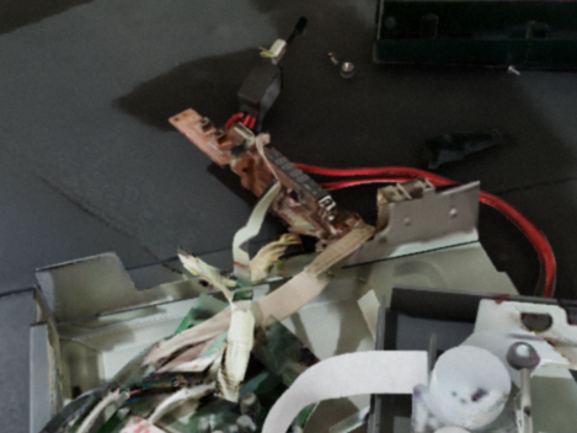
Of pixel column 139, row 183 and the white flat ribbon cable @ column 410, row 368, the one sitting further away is pixel column 139, row 183.
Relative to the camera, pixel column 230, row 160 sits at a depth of 33.9 centimeters.
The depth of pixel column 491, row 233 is 33.4 centimeters.
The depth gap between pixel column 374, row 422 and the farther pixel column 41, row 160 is 15.9 centimeters.
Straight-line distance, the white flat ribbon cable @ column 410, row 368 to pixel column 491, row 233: 12.7 centimeters.
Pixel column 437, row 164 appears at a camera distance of 36.4 centimeters.
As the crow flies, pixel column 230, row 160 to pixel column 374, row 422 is 15.2 centimeters.
